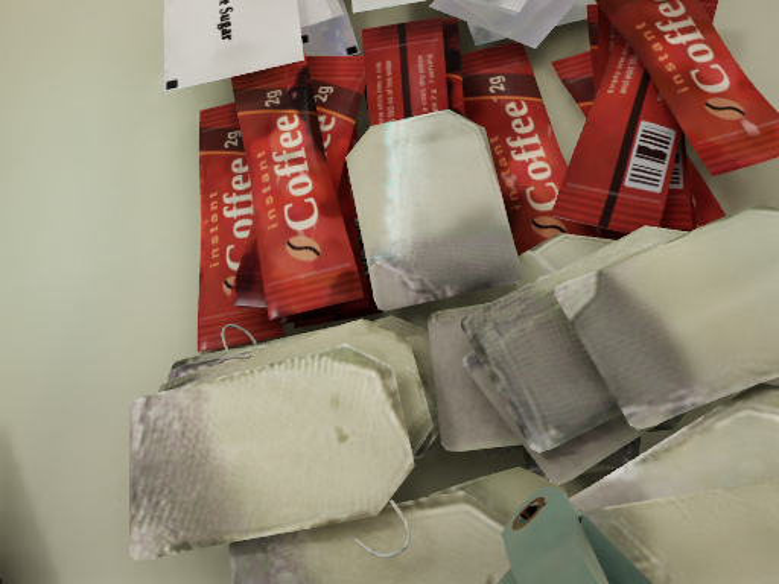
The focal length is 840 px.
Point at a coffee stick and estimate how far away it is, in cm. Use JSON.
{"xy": [680, 52], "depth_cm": 23.2}
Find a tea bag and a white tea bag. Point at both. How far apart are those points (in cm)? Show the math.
Tea bag: pixel (708, 301), depth ≈ 18.1 cm
White tea bag: pixel (291, 446), depth ≈ 17.8 cm
Difference across the image ≈ 9.5 cm
Depth difference = 18.1 - 17.8 = 0.3 cm
Distance = √(difference across the image² + depth difference²) = √(9.5² + 0.3²) = 9.5 cm
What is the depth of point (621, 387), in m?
0.173
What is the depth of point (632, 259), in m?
0.189
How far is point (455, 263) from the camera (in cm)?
20.9
